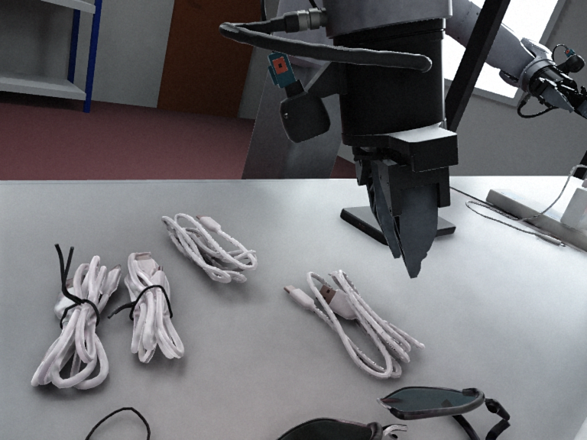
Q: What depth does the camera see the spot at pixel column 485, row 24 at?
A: 75.2 cm
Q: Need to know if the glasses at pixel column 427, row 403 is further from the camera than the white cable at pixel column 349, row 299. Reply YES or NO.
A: NO
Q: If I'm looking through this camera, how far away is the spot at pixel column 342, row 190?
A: 61.3 cm
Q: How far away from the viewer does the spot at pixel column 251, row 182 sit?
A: 53.2 cm
